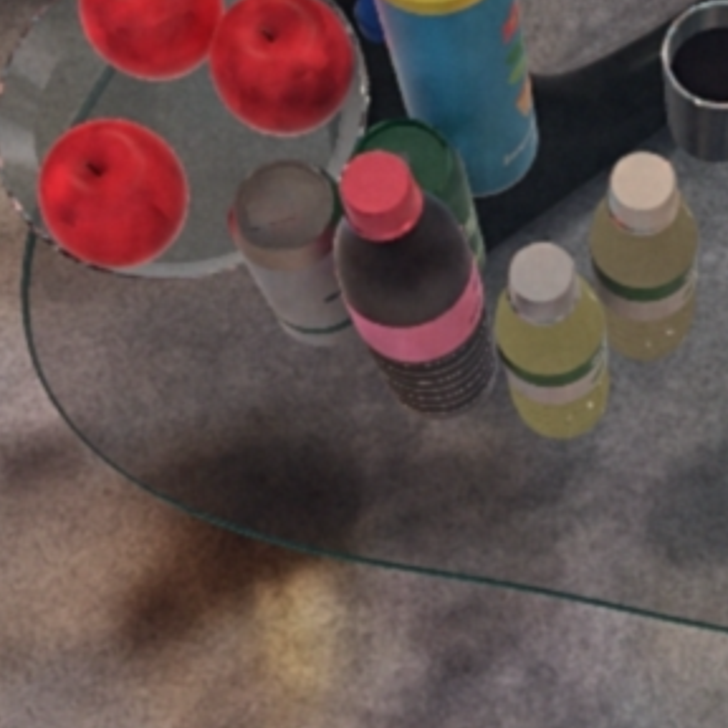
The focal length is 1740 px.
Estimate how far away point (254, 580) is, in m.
1.29
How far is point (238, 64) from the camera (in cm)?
89.7
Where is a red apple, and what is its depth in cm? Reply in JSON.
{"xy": [254, 59], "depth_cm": 89.6}
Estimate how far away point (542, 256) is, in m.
0.75
